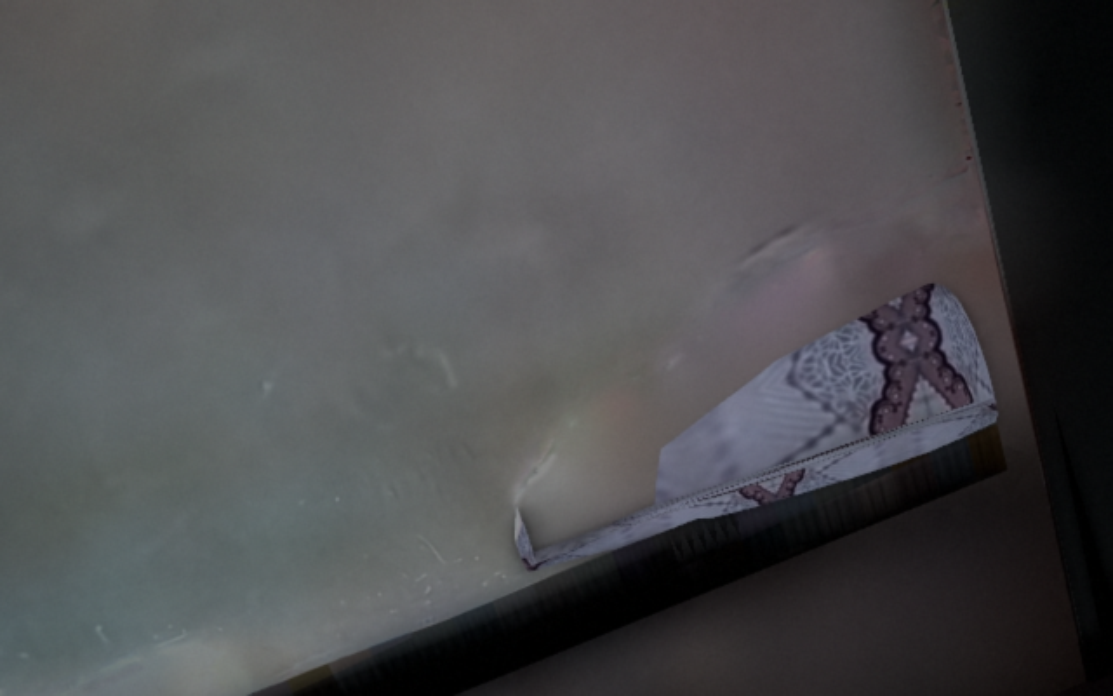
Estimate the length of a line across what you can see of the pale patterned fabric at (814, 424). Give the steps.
Real size ≈ 64.7 cm
Endpoints: (526, 569), (978, 343)
Size in pixels = √((978 - 526)² + (569 - 343)²) = 505 px
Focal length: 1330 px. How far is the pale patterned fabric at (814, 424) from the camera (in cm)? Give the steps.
Depth = focal length × real size / size in pixels = 1330 × 64.7 / 505 = 170.4 cm
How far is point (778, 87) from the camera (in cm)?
157.7
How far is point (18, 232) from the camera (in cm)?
145.8
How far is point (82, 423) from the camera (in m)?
1.53
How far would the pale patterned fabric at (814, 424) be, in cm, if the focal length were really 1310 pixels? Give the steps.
Depth = focal length × real size / size in pixels = 1310 × 64.7 / 505 = 167.8 cm
